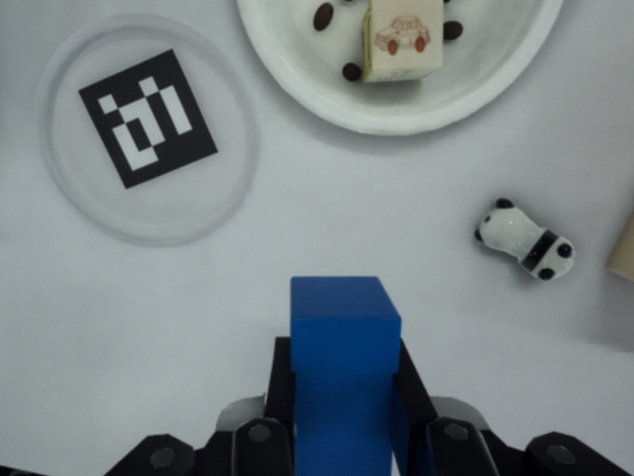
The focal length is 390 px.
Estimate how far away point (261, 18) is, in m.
0.181
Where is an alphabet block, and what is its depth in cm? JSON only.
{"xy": [406, 54], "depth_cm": 16.8}
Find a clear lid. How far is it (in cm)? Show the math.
Position in the image: (139, 151)
Edges: (146, 12), (146, 243)
Apparent size = 243 − 12 = 231 px
Actual size ≈ 11.7 cm
Depth = focal length × actual size / apparent size = 390 × 11.7 / 231 = 19.8 cm
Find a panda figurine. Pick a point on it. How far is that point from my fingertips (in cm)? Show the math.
Where the fingertips would meet: at (337, 363), depth ≈ 12.9 cm
Panda figurine: at (549, 247), depth ≈ 20.5 cm
Ahead = object depth − fingertip depth = 20.5 − 12.9 = 7.6 cm
Right of the fingertips ≈ 11.7 cm
Down from the fingertips ≈ -3.3 cm
Straight-line distance = √(ahead² + right² + down²) = √(7.6² + 11.7² + (-3.3)²) = 14.3 cm
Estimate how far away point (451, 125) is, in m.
0.208
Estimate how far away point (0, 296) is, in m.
0.234
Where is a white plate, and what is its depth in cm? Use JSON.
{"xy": [471, 61], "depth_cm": 19.5}
